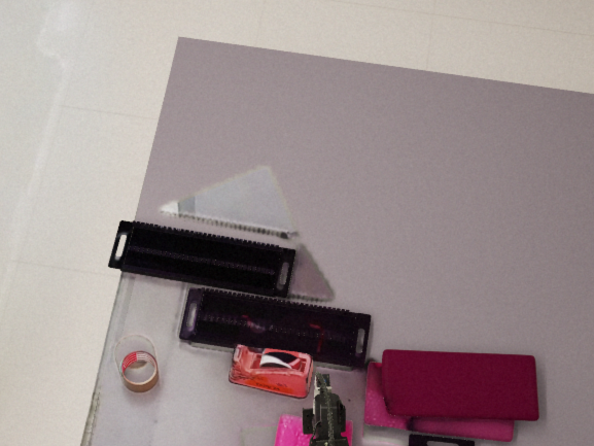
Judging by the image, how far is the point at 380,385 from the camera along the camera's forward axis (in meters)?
3.226

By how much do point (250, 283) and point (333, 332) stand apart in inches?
9.55

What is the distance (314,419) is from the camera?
3.089 meters

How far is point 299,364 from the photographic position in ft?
10.390

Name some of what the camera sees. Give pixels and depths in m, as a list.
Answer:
- black rack (283, 331): 3.293 m
- brown packing tape roll (138, 353): 3.228 m
- red tape dispenser (270, 381): 3.200 m

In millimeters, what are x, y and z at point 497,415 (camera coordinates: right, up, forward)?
(475, -455, 3171)

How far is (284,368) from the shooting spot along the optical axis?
317.1 centimetres

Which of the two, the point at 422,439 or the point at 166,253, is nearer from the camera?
the point at 422,439

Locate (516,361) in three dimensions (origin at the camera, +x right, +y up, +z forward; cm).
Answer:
(53.0, -33.4, 324.0)

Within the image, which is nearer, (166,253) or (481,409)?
(481,409)

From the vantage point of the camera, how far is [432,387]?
3.196m

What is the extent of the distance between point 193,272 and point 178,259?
0.053 metres

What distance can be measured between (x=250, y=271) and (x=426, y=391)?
21.29 inches

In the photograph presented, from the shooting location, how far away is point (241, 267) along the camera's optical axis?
3373 millimetres

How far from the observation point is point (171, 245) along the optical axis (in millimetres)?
3399

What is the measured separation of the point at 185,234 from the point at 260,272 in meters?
0.219

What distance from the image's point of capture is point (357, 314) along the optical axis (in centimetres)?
331.6
